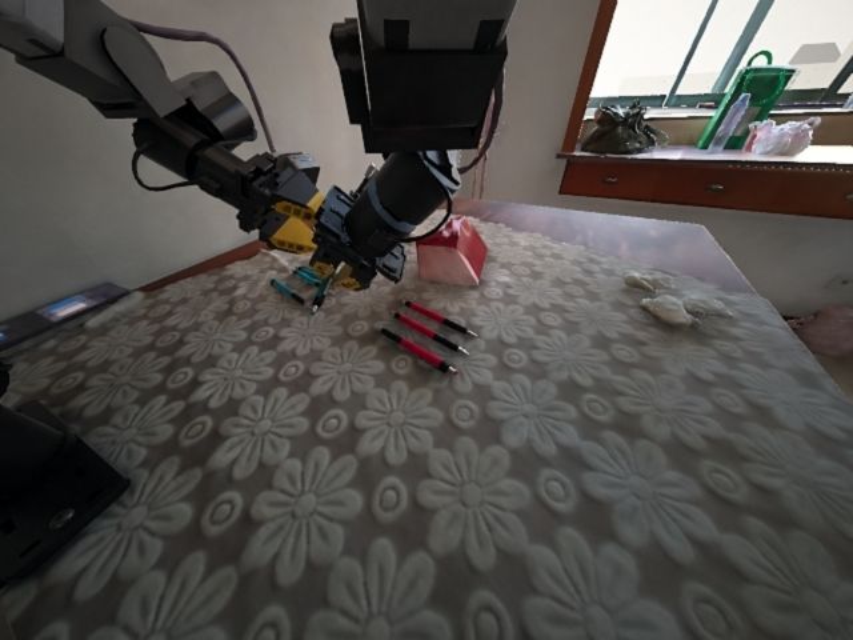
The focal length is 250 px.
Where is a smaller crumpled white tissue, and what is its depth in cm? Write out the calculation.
Pixel: (665, 280)
Edges: (624, 279), (673, 284)
Size in the image = sqrt((673 - 624)^2 + (284 - 279)^2) = 49 px
Actual size: about 8.4 cm
Distance from the camera = focal length * actual size / size in the image = 250 * 8.4 / 49 = 42.9 cm
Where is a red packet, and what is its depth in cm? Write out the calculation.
Pixel: (457, 239)
Edges: (451, 218), (451, 284)
Size in the image = 284 - 218 = 66 px
Actual size: about 11.8 cm
Distance from the camera = focal length * actual size / size in the image = 250 * 11.8 / 66 = 44.7 cm
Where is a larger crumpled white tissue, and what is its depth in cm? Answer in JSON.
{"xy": [665, 307], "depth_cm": 35.7}
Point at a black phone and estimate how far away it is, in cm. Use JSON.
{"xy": [12, 331], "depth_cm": 35.0}
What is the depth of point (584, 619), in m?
0.16
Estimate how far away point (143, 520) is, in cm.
20.0
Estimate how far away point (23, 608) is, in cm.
16.6
